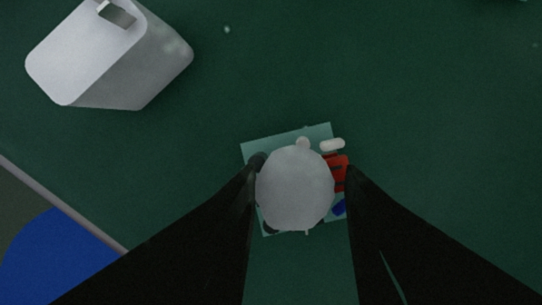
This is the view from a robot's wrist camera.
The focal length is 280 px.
How much lateral travel brings the tool tip in line with the white charger casing located at (113,30)? I need it in centimetres. No need to be exact. Reply in plain English. Probably 8 centimetres to the left.
Does pointing the jaws straight at the white charger casing located at (113,30) require an upward or a downward shift in the gripper camera image? Reply in plain English. Camera frame says up.
